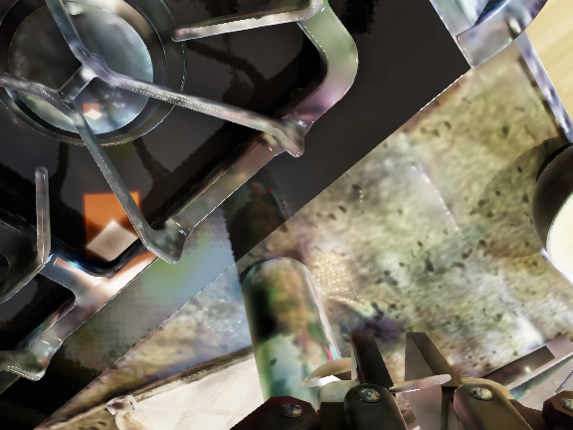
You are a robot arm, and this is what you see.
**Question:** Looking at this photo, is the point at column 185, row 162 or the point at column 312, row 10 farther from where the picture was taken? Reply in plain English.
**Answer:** Of the point at column 185, row 162 and the point at column 312, row 10, the camera is farther from the point at column 185, row 162.

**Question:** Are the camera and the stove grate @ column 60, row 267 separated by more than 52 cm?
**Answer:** No

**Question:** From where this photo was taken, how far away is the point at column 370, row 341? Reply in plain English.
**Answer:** The point at column 370, row 341 sits 15.8 cm from the camera.

